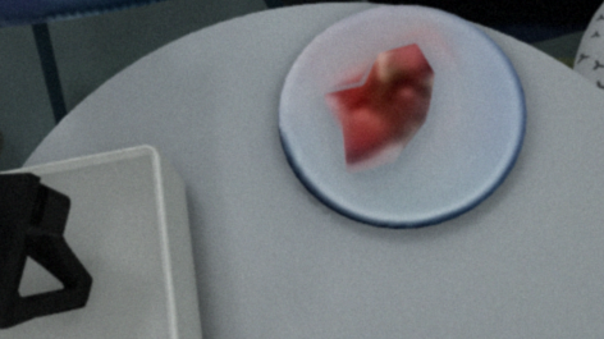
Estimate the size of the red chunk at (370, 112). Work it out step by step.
Actual span ≈ 6.5 cm
Edge pixels: (335, 125), (432, 92)
Apparent span = √((432 - 335)² + (125 - 92)²) = 102 px
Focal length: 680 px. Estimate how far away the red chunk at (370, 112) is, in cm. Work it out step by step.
Distance = focal length × actual span / apparent span = 680 × 6.5 / 102 = 43.3 cm
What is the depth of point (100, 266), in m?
0.40
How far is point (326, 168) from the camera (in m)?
0.45
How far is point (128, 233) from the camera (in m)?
0.40
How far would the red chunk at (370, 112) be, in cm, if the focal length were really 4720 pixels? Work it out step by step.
Distance = focal length × actual span / apparent span = 4720 × 6.5 / 102 = 300.8 cm
